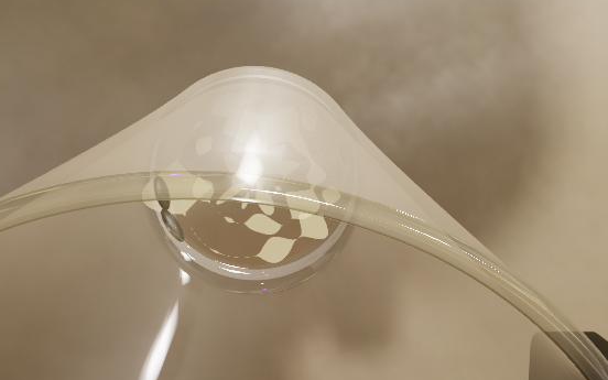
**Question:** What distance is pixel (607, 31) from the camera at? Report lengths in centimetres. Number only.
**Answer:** 26.1

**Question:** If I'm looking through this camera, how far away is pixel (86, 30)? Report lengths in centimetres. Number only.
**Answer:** 25.3

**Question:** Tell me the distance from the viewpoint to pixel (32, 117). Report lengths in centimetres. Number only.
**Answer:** 25.9

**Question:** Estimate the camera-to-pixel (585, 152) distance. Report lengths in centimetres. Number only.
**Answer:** 27.2

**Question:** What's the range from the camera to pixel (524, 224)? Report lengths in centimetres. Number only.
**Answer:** 27.8

